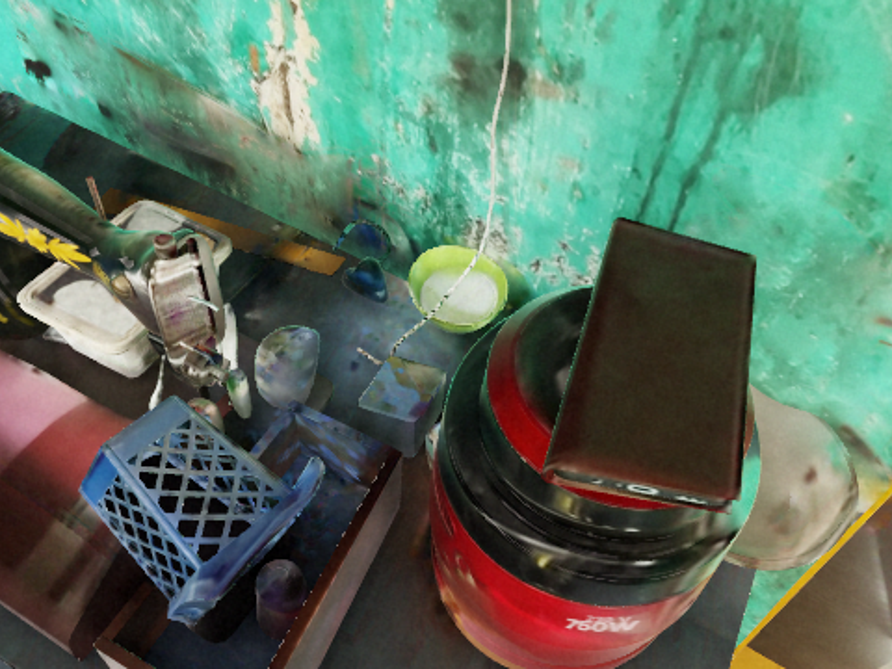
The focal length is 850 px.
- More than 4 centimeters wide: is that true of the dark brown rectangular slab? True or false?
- true
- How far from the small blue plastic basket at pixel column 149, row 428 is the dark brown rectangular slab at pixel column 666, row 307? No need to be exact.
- 32 centimeters
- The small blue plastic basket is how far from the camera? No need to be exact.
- 53 centimeters
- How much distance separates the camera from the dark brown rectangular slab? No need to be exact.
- 48 centimeters
